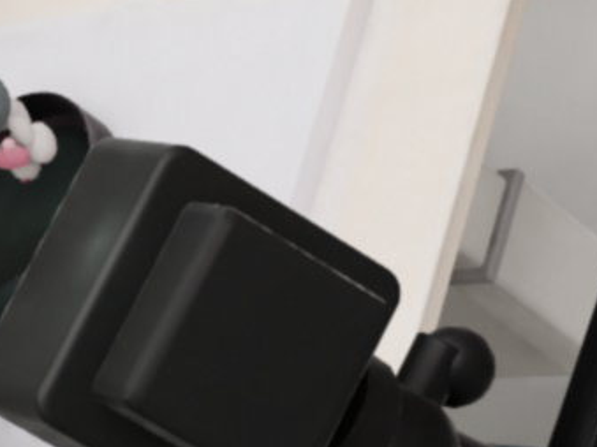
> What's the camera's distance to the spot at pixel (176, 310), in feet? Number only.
5
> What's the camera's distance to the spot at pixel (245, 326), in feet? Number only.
5
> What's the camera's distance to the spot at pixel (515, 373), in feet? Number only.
10
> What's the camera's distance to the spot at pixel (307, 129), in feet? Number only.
8
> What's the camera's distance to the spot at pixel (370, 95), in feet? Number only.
8
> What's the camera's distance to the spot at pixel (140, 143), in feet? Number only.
5
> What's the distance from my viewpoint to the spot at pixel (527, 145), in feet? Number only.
11
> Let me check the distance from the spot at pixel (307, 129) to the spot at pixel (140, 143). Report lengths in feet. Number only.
3
